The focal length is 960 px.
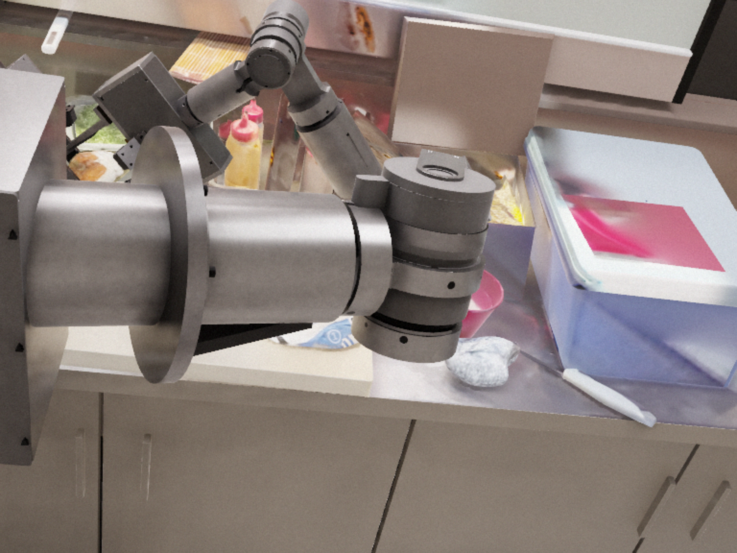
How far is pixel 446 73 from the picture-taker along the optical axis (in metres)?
1.65

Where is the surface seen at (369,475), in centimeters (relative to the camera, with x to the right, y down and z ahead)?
(0.2, 32.6, 157.3)

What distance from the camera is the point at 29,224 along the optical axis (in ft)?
2.32

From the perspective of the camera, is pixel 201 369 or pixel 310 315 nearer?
pixel 310 315

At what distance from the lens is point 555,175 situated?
160.5 cm

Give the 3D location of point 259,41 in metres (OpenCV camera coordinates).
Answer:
(-0.126, -0.272, 1.113)

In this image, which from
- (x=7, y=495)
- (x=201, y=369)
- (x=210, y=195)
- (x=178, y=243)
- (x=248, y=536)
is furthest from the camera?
(x=248, y=536)

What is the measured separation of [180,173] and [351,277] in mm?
182

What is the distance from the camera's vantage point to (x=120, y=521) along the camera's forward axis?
161.7 centimetres

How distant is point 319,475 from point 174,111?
2.225 feet

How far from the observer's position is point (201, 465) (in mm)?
1536

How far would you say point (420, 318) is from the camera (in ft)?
2.95

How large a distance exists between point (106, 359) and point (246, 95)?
45.3 centimetres

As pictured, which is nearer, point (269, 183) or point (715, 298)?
point (715, 298)

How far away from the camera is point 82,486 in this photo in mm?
1524

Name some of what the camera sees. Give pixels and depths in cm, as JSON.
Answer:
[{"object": "slender white utensil", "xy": [620, 399], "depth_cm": 148.0}]

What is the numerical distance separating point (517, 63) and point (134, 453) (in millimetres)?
907

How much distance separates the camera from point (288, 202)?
0.83m
